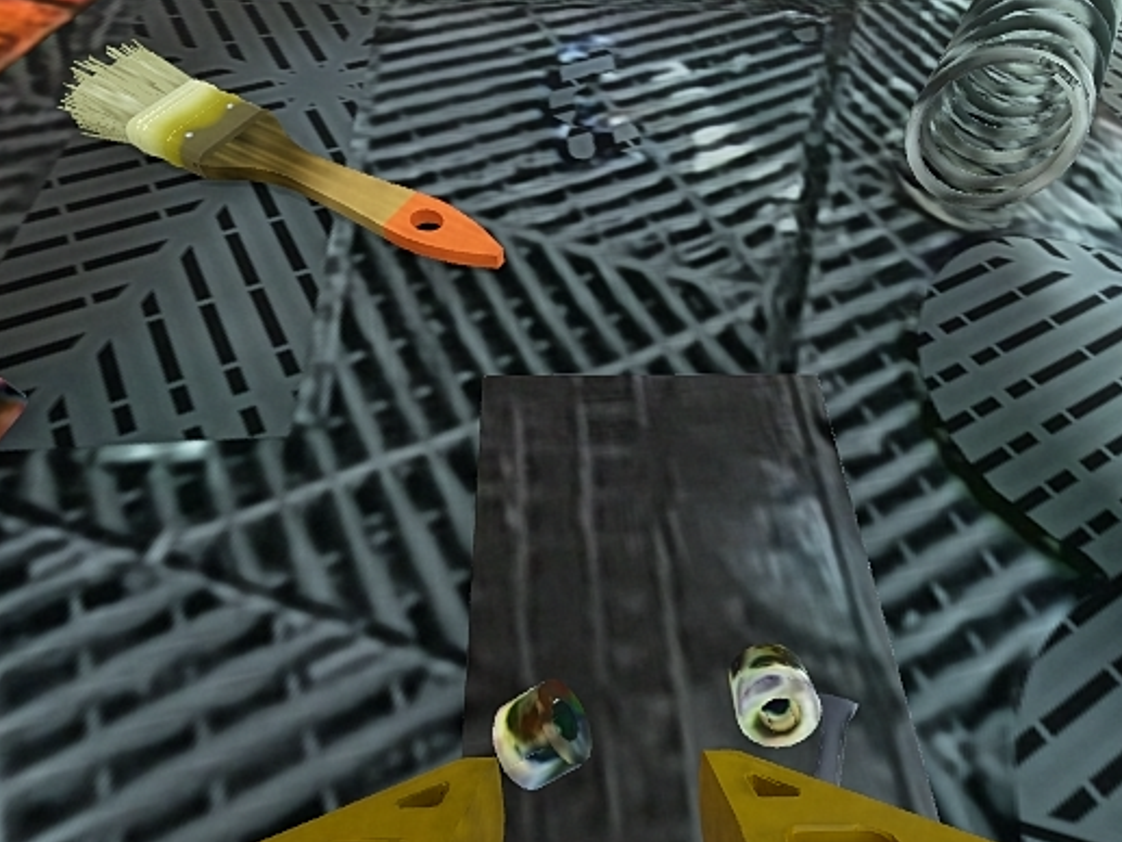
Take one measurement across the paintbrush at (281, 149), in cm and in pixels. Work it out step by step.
True span ≈ 15.9 cm
Opposite edges: (76, 74), (472, 219)
Span in the image = sqrt((472 - 76)^2 + (219 - 74)^2) = 422 px
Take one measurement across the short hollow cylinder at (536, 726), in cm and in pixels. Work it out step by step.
True span ≈ 1.7 cm
Opposite edges: (519, 696), (563, 774)
Span in the image = sqrt((563 - 519)^2 + (774 - 696)^2) = 90 px
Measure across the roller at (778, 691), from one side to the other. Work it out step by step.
True span ≈ 1.8 cm
Opposite edges: (735, 713), (809, 677)
Span in the image = sqrt((809 - 735)^2 + (713 - 677)^2) = 82 px
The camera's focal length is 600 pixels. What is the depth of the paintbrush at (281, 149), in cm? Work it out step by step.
Depth = focal length * true span / span in the image = 600 * 15.9 / 422 = 22.6 cm
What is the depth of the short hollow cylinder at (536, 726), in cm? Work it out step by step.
Depth = focal length * true span / span in the image = 600 * 1.7 / 90 = 11.3 cm
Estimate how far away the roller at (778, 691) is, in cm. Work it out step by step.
Depth = focal length * true span / span in the image = 600 * 1.8 / 82 = 13.2 cm
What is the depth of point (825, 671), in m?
0.15
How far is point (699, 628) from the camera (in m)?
0.15
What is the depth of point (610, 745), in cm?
13.6
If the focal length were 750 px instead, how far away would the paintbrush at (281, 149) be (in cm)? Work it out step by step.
Depth = focal length * true span / span in the image = 750 * 15.9 / 422 = 28.3 cm
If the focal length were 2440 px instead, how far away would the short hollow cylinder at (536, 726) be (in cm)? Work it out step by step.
Depth = focal length * true span / span in the image = 2440 * 1.7 / 90 = 46.1 cm
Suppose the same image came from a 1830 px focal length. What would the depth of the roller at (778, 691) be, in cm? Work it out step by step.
Depth = focal length * true span / span in the image = 1830 * 1.8 / 82 = 40.2 cm
